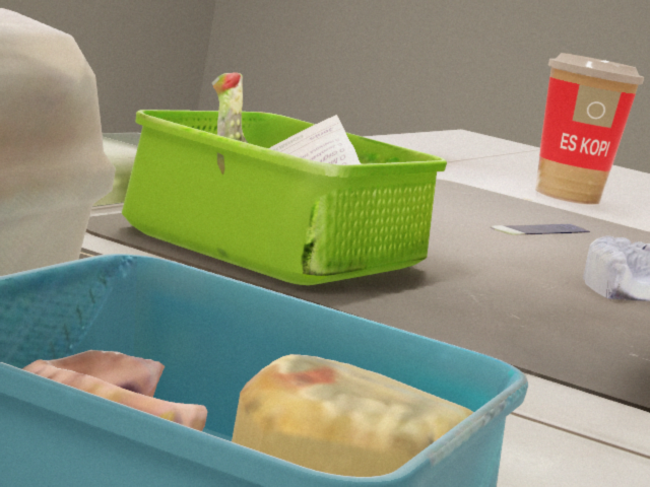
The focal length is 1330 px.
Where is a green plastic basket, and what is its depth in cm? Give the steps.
Position in the image: (207, 210)
Edge pixels: (134, 159), (429, 236)
Apparent size = sqrt((429 - 134)^2 + (236 - 159)^2) = 305 px
Real size ≈ 17.1 cm
Distance = focal length * real size / apparent size = 1330 * 17.1 / 305 = 74.6 cm
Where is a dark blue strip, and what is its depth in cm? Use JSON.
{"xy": [572, 227], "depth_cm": 103.8}
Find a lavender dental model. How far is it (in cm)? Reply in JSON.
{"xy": [614, 273], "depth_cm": 80.0}
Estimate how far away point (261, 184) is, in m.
0.680
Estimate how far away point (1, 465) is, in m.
0.304
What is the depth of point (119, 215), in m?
0.773
